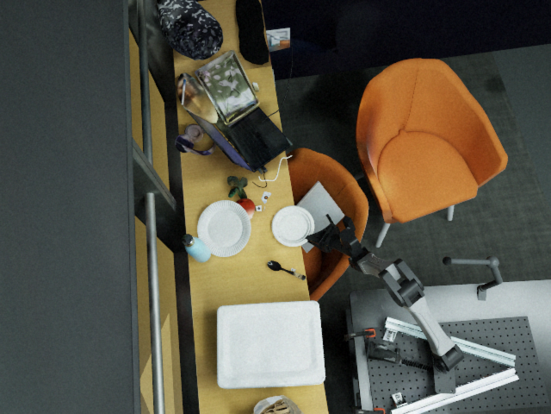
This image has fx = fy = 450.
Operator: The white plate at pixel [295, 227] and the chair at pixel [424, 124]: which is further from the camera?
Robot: chair
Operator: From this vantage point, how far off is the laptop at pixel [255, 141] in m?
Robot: 1.94
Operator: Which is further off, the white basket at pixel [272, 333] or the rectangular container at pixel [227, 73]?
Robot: rectangular container
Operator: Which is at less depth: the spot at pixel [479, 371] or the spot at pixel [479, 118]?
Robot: spot at pixel [479, 371]
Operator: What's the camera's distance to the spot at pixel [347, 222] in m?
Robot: 1.71
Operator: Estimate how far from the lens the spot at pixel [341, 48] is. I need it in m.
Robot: 2.73
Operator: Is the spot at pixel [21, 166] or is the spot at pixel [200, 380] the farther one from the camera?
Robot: spot at pixel [200, 380]
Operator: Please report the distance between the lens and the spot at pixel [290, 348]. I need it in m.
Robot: 1.51
